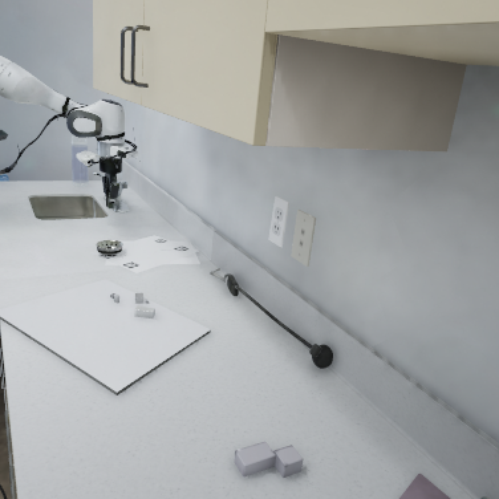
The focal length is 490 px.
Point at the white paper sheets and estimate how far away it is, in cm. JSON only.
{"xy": [163, 252], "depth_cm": 160.4}
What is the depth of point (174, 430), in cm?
83.0
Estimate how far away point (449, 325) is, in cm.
79.5
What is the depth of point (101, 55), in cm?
128.7
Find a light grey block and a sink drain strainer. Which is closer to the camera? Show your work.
Light grey block: at (262, 450), depth ≈ 77.3 cm
Sink drain strainer: at (112, 247), depth ≈ 157.8 cm
Comparison: 77.3 < 157.8
Closer: light grey block
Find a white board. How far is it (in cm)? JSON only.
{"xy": [105, 341], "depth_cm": 105.3}
